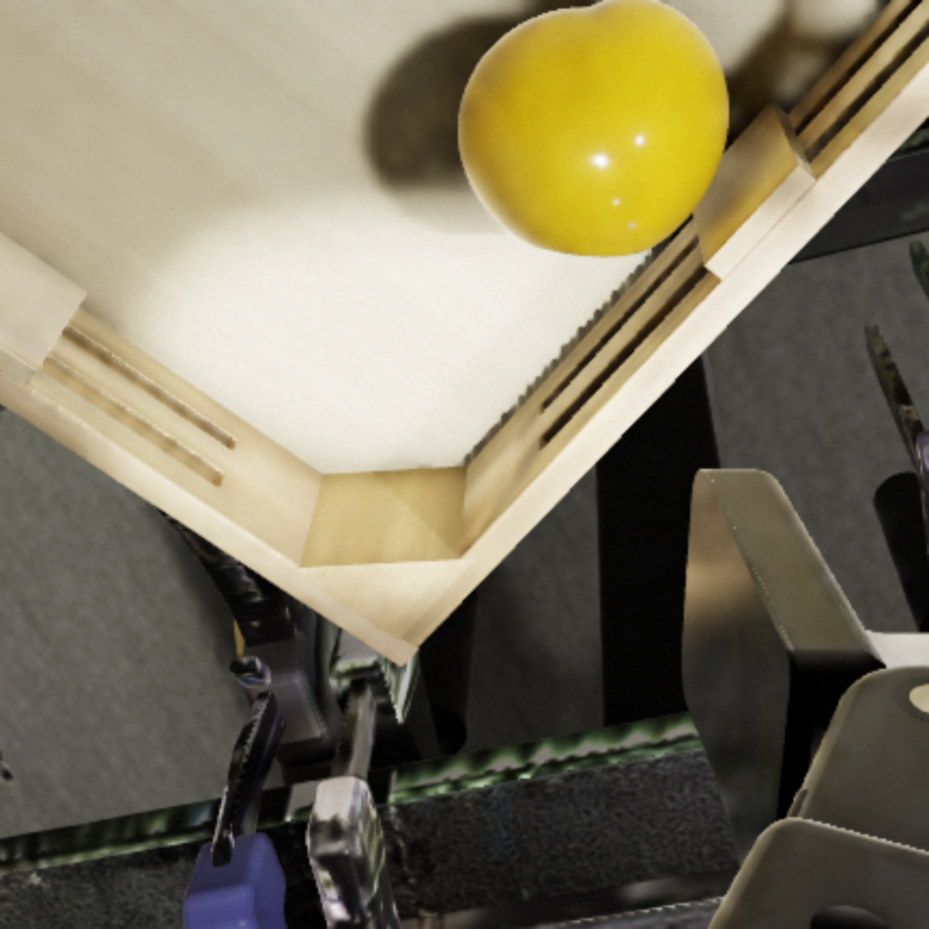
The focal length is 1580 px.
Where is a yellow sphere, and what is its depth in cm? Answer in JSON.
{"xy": [646, 127], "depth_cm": 34.6}
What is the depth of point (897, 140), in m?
0.34
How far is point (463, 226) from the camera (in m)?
0.41
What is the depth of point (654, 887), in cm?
45.3
